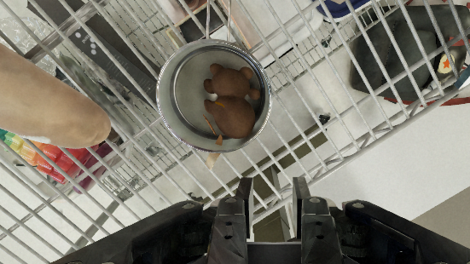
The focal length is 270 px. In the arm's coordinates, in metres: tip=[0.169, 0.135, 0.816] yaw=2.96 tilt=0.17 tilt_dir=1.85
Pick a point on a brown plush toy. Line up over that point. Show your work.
Brown plush toy: pixel (235, 108)
Where the gripper would land: (253, 72)
Error right in the picture ≈ -0.026 m
Error up in the picture ≈ 0.036 m (measured parallel to the ground, though from here the point appears below the landing spot)
Picture right, in the arm's axes = (cos(yaw), sin(yaw)) = (cos(2.96), sin(2.96)) = (-0.984, 0.181)
Picture up, in the arm's axes = (-sin(yaw), cos(yaw)) = (-0.181, -0.984)
Move = error right · picture right + error up · picture up = -0.026 · (-0.984, 0.181) + 0.036 · (-0.181, -0.984) = (0.019, -0.040) m
Target = tip + move = (0.169, 0.135) + (0.019, -0.040) = (0.188, 0.095) m
Length of the move = √(0.019² + (-0.040)²) = 0.044 m
Lined up before moving (within 0.02 m)? 0.044 ≥ 0.02, so no
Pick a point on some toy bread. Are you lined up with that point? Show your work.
Toy bread: pixel (50, 108)
Where the gripper would land: (253, 72)
Error right in the picture ≈ -0.159 m
Error up in the picture ≈ 0.044 m (measured parallel to the ground, though from here the point appears below the landing spot)
Picture right, in the arm's axes = (cos(yaw), sin(yaw)) = (cos(2.96), sin(2.96)) = (-0.984, 0.181)
Picture up, in the arm's axes = (-sin(yaw), cos(yaw)) = (-0.181, -0.984)
Move = error right · picture right + error up · picture up = -0.159 · (-0.984, 0.181) + 0.044 · (-0.181, -0.984) = (0.148, -0.072) m
Target = tip + move = (0.169, 0.135) + (0.148, -0.072) = (0.317, 0.063) m
Length of the move = √(0.148² + (-0.072)²) = 0.165 m
Lined up (within 0.02 m)? 0.165 ≥ 0.02, so no
